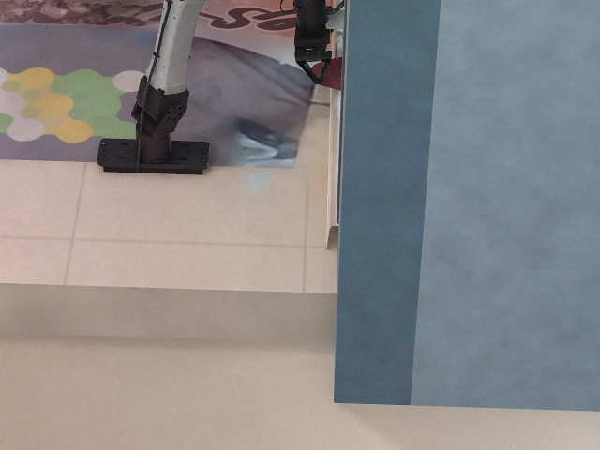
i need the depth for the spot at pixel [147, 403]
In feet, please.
10.8
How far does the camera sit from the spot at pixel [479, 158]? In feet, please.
9.7
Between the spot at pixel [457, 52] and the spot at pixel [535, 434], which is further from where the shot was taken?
spot at pixel [535, 434]
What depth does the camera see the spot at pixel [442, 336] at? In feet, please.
10.5
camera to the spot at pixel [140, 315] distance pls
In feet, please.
11.1
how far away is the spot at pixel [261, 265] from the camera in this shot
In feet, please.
11.1
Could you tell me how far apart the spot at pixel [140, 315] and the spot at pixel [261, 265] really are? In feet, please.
0.7
